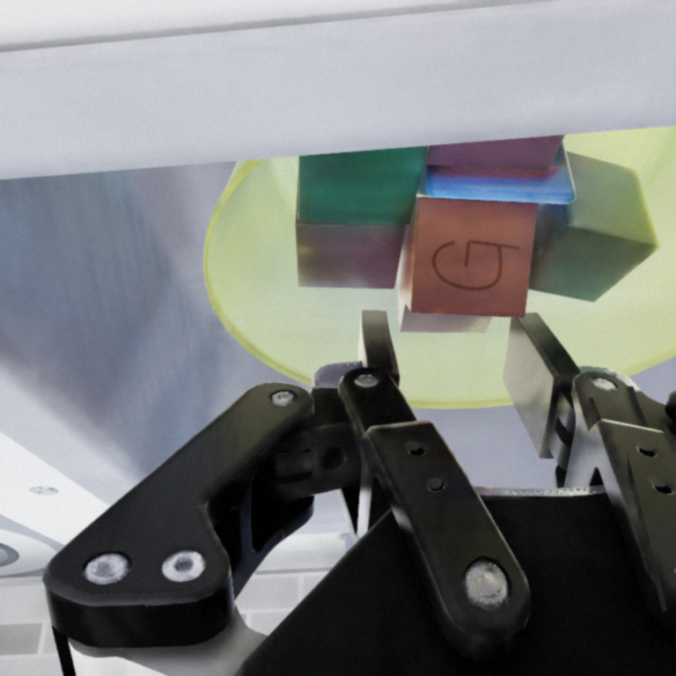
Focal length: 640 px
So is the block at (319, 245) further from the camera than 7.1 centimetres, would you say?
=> yes
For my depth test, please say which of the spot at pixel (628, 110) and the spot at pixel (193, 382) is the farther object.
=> It would be the spot at pixel (193, 382).
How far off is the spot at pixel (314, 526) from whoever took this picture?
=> It's 20.8 centimetres away.
